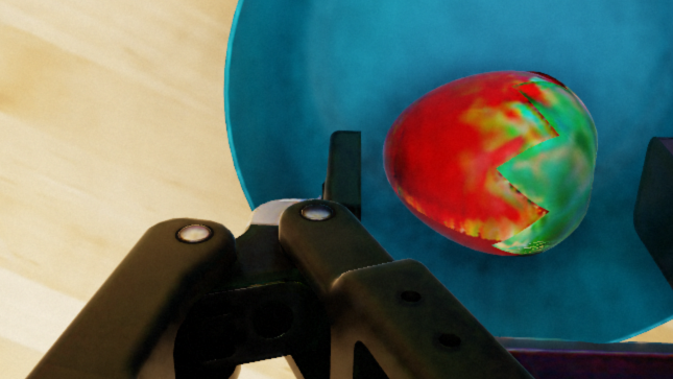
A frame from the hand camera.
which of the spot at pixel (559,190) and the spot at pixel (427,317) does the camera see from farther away The spot at pixel (559,190)
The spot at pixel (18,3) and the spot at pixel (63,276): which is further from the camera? The spot at pixel (63,276)
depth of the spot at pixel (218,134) 22.5cm
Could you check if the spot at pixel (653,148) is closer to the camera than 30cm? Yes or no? Yes
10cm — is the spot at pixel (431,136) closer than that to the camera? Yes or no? No
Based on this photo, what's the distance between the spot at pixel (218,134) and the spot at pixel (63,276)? 7.3cm
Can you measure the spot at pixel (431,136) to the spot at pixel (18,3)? 12.3cm
